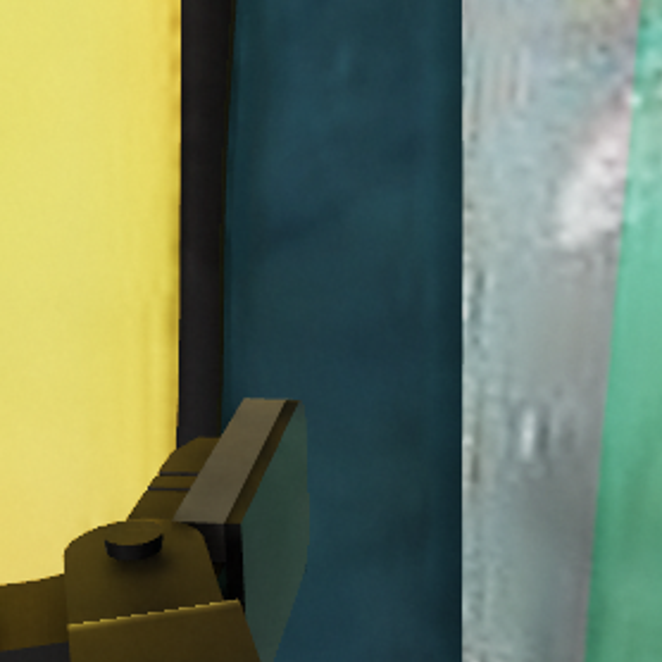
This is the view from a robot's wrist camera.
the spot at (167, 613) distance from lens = 94 millimeters
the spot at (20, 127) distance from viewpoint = 214 millimeters
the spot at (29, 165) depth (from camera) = 216 millimeters
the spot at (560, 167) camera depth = 198 millimeters
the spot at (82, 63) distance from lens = 210 millimeters
